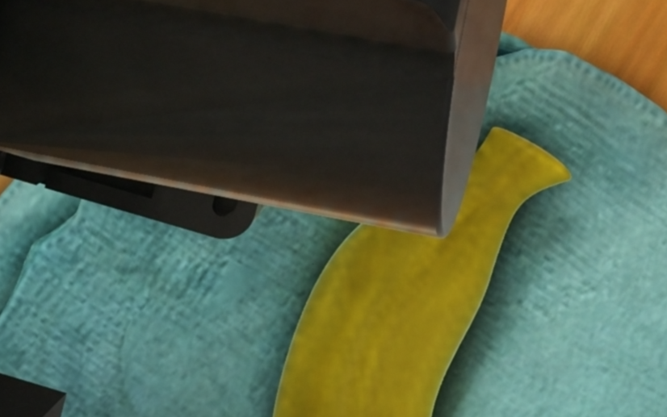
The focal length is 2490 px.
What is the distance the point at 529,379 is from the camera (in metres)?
0.483

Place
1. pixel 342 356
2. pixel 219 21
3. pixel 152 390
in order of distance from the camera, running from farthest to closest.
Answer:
pixel 152 390
pixel 342 356
pixel 219 21

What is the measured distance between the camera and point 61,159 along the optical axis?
252 mm

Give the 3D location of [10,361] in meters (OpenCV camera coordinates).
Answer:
(-0.063, 0.030, 0.482)

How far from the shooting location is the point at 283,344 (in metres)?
0.486

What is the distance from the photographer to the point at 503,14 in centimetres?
28.2

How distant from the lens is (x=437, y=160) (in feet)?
0.778

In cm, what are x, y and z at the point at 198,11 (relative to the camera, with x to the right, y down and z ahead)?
(-1.3, -1.8, 23.2)

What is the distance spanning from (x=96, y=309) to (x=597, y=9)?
0.396ft

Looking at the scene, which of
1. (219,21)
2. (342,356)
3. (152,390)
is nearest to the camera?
(219,21)

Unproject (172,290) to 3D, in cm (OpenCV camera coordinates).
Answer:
(-3.2, 1.6, 48.8)

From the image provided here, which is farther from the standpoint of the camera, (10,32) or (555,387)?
(555,387)

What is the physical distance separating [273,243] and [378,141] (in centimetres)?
24.8

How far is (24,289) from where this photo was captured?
0.485 m

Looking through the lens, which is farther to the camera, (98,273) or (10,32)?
(98,273)

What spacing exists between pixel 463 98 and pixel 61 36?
0.133ft

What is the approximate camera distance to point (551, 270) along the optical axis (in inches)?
19.22

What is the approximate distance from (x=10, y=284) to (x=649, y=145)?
130 mm

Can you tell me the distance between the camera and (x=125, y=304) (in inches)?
19.18

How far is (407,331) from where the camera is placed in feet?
1.504

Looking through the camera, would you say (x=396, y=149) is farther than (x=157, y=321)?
No

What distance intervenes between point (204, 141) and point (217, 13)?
1.6 centimetres

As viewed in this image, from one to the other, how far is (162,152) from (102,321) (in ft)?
0.801
